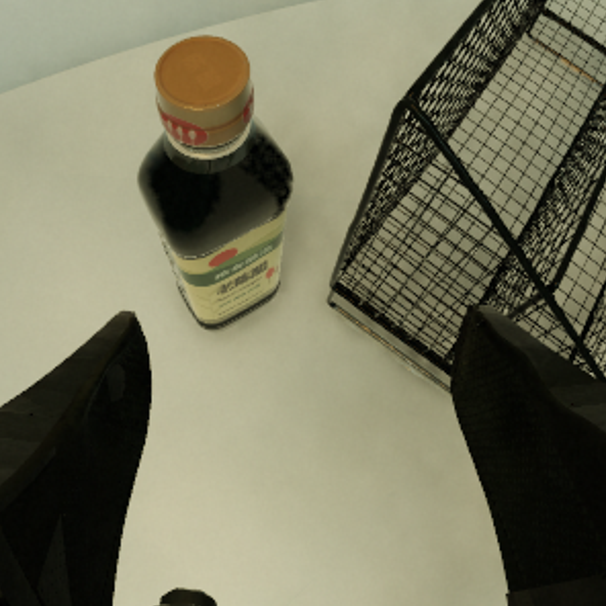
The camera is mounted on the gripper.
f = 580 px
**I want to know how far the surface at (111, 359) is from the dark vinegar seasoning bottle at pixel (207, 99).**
Somewhere around 10.9 cm.

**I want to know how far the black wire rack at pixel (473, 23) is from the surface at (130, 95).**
Somewhere around 33.7 cm.

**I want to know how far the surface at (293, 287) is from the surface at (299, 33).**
Somewhere around 23.9 cm.

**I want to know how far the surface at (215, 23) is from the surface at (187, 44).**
Somewhere around 34.3 cm.

